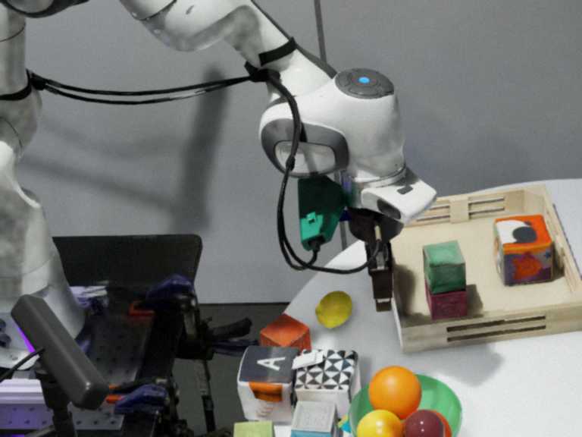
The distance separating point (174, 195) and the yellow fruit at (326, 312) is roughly 1.1 metres.
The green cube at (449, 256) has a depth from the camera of 2.0 metres.
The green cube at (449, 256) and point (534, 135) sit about 0.9 metres from each other.
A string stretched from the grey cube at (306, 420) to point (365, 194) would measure 0.3 metres.
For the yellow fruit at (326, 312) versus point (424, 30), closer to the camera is the yellow fruit at (326, 312).
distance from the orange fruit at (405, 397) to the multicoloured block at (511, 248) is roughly 0.4 metres
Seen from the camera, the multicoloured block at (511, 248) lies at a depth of 2.0 metres.
